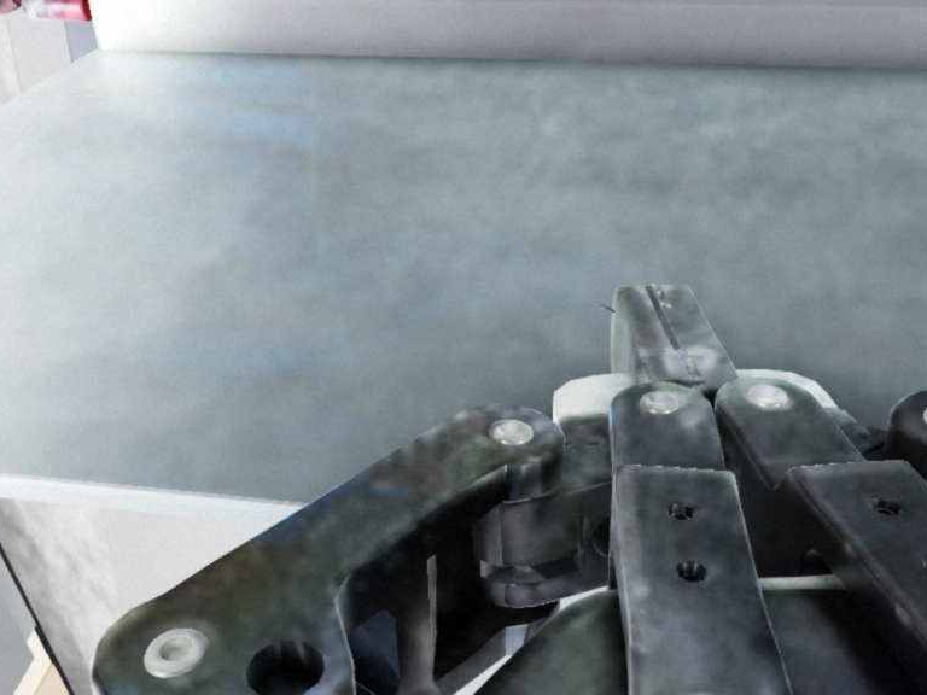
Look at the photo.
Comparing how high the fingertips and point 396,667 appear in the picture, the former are higher.
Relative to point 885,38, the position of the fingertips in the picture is lower.
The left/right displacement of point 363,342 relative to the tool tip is 4.7 cm left.
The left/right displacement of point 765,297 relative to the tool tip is 3.0 cm right.
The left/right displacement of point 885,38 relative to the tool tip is 10.3 cm right.
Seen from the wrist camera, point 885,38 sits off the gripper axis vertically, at 1.7 cm up.
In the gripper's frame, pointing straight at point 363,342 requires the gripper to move down.
